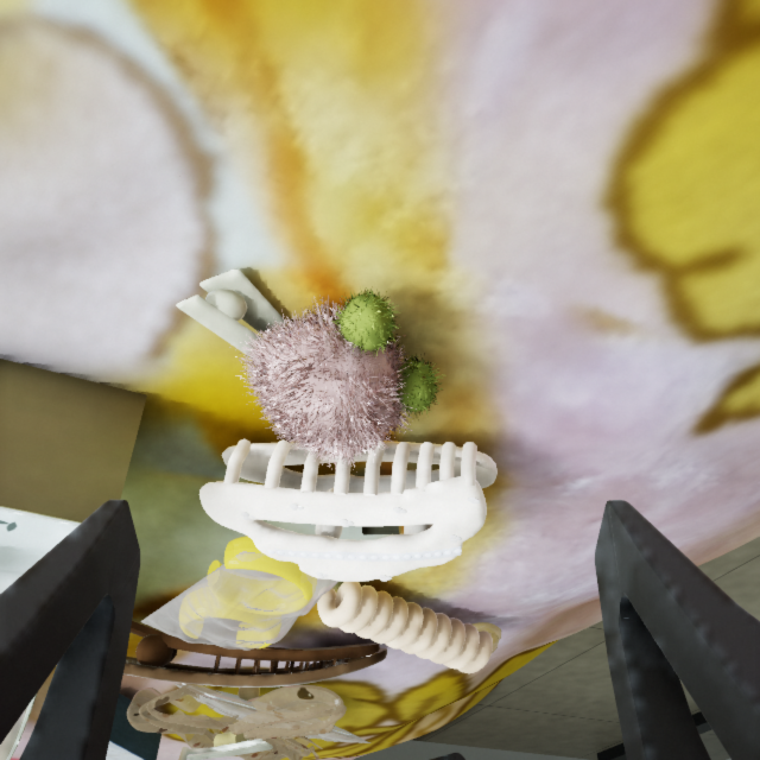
To line the gripper up with the brown oval hair clip at (146,660), it needs to move 3.2 inches left.
Aligning the TCP with the pink fluffy hair clip at (321,403) requires a shift to the left.
Measured sideways from the fingers, the position of the spot at pixel (153,417) is 2.4 inches left.
The straight-line distance between the gripper tips and the spot at pixel (285,399) is 2.2 inches.
In the pointing direction, the distance still to close between the jaws and the brown oval hair clip at (146,660) is 3.3 inches.
The side of the gripper that the spot at pixel (194,381) is on is the left.
Only counting the approach direction, the pink fluffy hair clip at (321,403) is forward of the fingertip plane by 1.9 inches.
